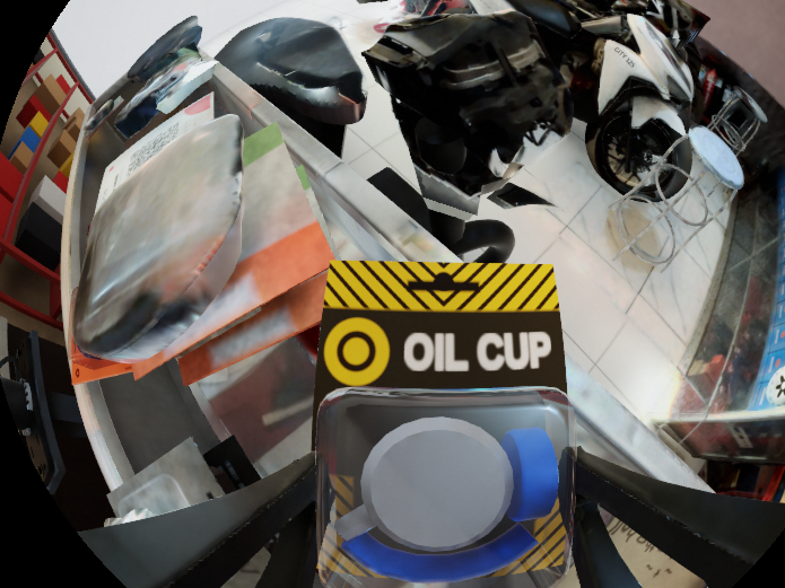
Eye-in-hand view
approach-axis distance from the jaw tips to the blister pack @ (146, 249) (millimeters)	31
the blister pack @ (146, 249) offset left or right of the jaws (millimeters; use signs: + is right)	-127
